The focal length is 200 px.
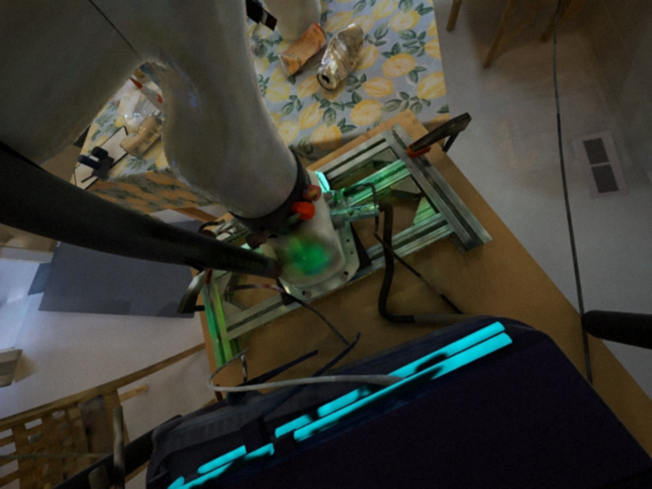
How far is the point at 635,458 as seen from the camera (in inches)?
3.58

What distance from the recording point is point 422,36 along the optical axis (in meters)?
0.517

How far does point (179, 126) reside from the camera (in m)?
0.158

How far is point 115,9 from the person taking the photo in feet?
0.286

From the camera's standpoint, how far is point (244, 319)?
0.377 meters

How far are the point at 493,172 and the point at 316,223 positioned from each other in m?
1.300

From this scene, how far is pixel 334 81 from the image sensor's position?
1.703ft

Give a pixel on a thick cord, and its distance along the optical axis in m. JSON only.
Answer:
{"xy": [399, 317], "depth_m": 0.325}

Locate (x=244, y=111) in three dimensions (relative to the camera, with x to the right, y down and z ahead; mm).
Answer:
(-60, -98, 147)

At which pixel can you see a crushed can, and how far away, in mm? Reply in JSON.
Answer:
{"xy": [312, 36], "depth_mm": 575}

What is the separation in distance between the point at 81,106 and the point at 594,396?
296 millimetres

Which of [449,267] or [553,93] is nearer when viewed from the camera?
[449,267]

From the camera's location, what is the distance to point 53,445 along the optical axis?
72.5cm

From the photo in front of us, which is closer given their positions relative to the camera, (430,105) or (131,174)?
(430,105)

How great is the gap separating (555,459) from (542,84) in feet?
6.042

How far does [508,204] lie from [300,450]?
137.9 cm

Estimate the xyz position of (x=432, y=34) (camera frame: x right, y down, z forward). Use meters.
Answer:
(0.272, -0.536, 0.511)

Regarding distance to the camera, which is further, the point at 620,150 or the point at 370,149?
the point at 620,150

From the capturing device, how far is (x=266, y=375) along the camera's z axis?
0.219 m
